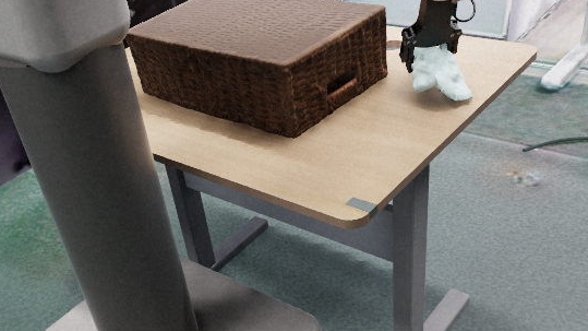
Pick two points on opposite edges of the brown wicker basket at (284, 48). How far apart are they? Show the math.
Actual size ≈ 45.4 cm
Edge pixels: (130, 46), (385, 77)
Size in pixels = √((385 - 130)² + (77 - 46)²) = 257 px
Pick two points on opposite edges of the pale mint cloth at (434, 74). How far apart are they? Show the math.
Actual size ≈ 7.5 cm
Edge pixels: (412, 78), (460, 70)
Size in pixels = √((460 - 412)² + (78 - 70)²) = 49 px
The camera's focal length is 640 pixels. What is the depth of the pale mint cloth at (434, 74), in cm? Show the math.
Depth = focal length × actual size / size in pixels = 640 × 7.5 / 49 = 98.0 cm
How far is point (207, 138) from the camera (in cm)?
104.2
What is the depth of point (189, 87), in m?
1.104
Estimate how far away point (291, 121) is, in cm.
97.6
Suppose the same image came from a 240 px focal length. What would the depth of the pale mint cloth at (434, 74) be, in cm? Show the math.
Depth = focal length × actual size / size in pixels = 240 × 7.5 / 49 = 36.7 cm
